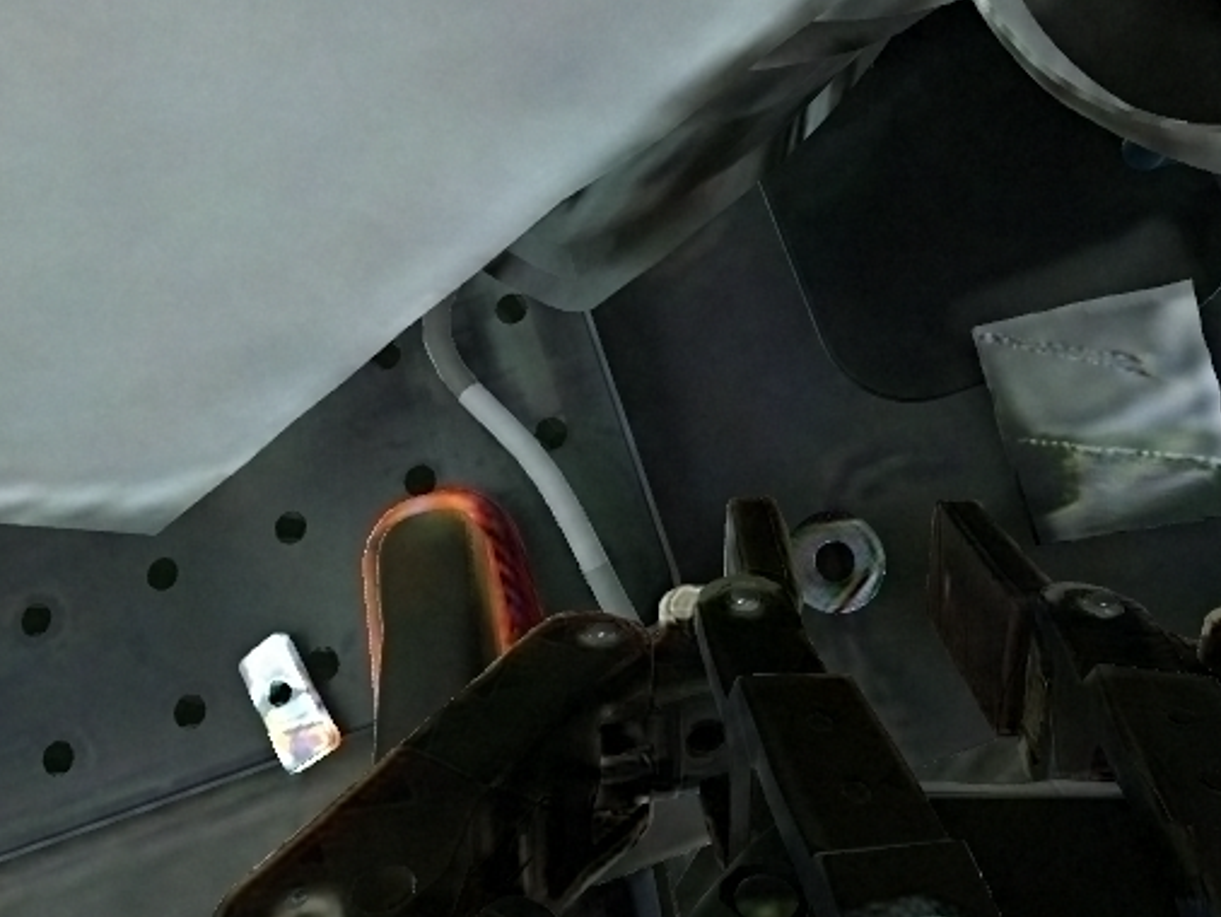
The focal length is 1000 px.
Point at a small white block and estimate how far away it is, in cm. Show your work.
Pixel: (266, 664)
Endpoints: (259, 644), (316, 759)
Size in the image = √((316 − 259)² + (759 − 644)²) = 128 px
Actual size ≈ 2.2 cm
Depth = focal length × actual size ÷ size in the image = 1000 × 2.2 ÷ 128 = 17.2 cm
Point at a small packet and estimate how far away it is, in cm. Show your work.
Pixel: (1089, 389)
Endpoints: (1083, 302), (1132, 530)
Size in the image = √((1132 − 1083)² + (530 − 302)²) = 233 px
Actual size ≈ 4.3 cm
Depth = focal length × actual size ÷ size in the image = 1000 × 4.3 ÷ 233 = 18.5 cm
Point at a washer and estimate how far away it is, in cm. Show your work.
Pixel: (867, 544)
Endpoints: (829, 511), (851, 610)
Size in the image = √((851 − 829)² + (610 − 511)²) = 101 px
Actual size ≈ 1.8 cm
Depth = focal length × actual size ÷ size in the image = 1000 × 1.8 ÷ 101 = 17.8 cm
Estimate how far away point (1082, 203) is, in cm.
19.3
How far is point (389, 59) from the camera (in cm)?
3.7
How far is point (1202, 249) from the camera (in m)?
0.189
